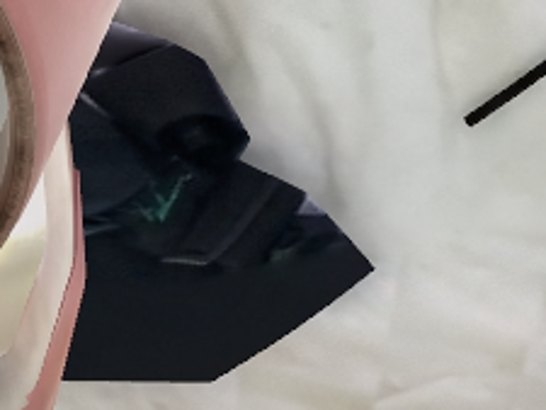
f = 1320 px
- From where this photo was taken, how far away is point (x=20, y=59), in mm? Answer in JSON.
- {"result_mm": 239}
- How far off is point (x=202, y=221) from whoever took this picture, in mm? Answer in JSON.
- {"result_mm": 504}
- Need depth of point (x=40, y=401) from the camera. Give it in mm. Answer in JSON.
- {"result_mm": 347}
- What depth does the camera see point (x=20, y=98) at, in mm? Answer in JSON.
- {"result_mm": 243}
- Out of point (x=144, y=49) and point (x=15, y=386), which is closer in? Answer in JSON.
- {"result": "point (x=15, y=386)"}
